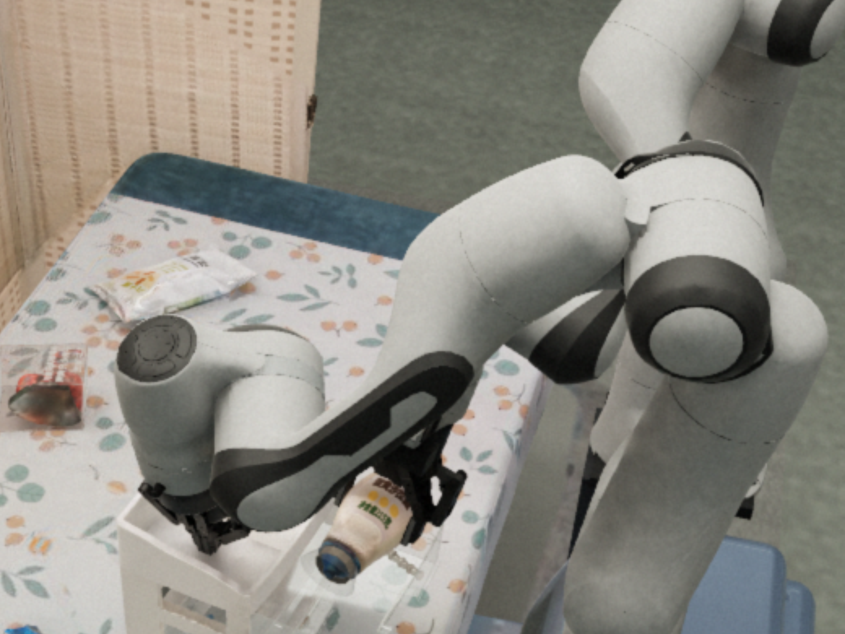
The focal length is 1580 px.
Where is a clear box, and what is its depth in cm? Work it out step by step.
Pixel: (46, 382)
Endpoints: (40, 344), (41, 430)
Size in pixels = √((41 - 40)² + (430 - 344)²) = 86 px
Real size ≈ 10.9 cm
Depth = focal length · real size / size in pixels = 1580 · 10.9 / 86 = 200.3 cm
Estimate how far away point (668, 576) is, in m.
1.34
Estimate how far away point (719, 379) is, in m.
1.18
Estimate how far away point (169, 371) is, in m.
1.31
